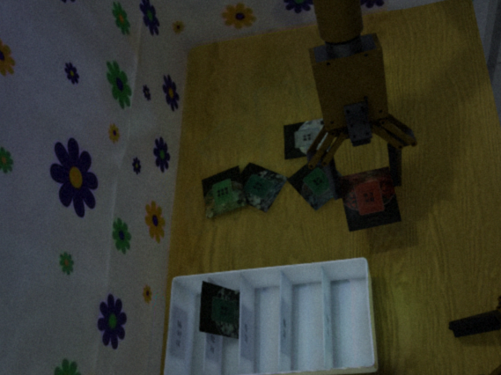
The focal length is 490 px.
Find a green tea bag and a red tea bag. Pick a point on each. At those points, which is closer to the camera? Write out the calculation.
Green tea bag: at (229, 190), depth ~ 89.3 cm
Red tea bag: at (366, 208), depth ~ 72.7 cm
Comparison: 72.7 < 89.3
Answer: red tea bag
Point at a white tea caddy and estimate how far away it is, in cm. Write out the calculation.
Position in the image: (293, 341)
Edge pixels: (167, 330), (374, 314)
Apparent size = sqrt((374 - 167)**2 + (330 - 314)**2) = 208 px
Real size ~ 31.9 cm
Depth = focal length * real size / apparent size = 490 * 31.9 / 208 = 75.1 cm
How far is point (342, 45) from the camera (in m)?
0.541
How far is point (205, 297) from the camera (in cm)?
74.7
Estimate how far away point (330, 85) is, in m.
0.578
